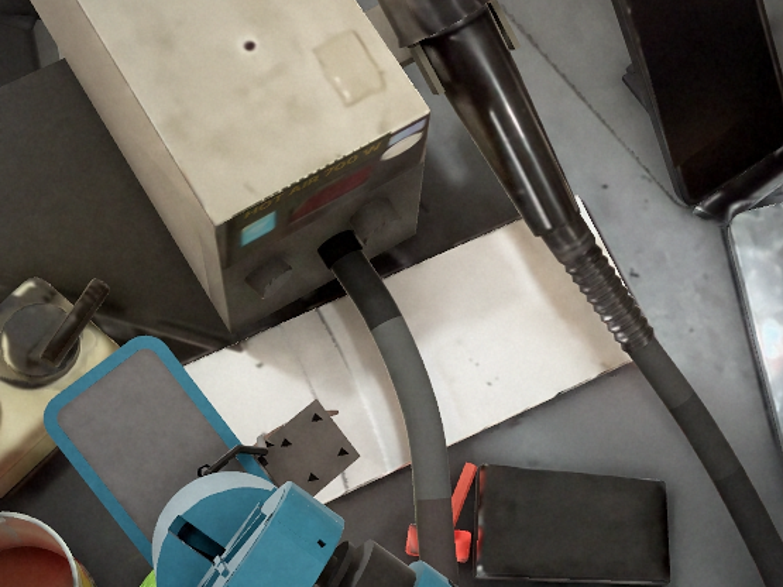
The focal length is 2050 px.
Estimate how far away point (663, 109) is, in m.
0.996
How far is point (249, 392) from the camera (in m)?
0.981
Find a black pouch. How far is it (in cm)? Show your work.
Location: (617, 545)
Edges: (474, 521), (668, 528)
Size in the image = sqrt((668 - 474)**2 + (528 - 521)**2) = 194 px
Actual size ~ 9.3 cm
Depth = focal length * actual size / size in the image = 2050 * 9.3 / 194 = 98.3 cm
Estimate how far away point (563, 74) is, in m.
1.057
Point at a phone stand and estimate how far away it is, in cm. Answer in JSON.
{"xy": [782, 167], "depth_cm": 104.2}
